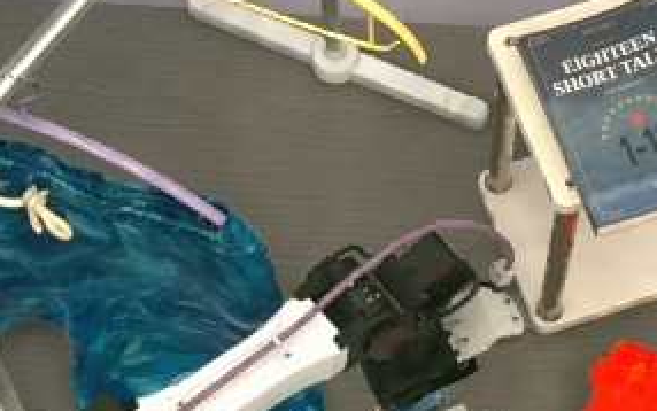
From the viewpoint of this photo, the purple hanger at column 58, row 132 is 1.4 metres away.
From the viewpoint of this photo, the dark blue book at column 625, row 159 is 1.5 metres away.
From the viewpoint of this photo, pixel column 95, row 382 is 1.8 metres away.
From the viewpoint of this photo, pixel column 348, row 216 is 1.9 metres away.
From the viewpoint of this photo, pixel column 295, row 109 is 2.0 metres away.
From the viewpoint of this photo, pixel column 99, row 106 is 2.0 metres away.
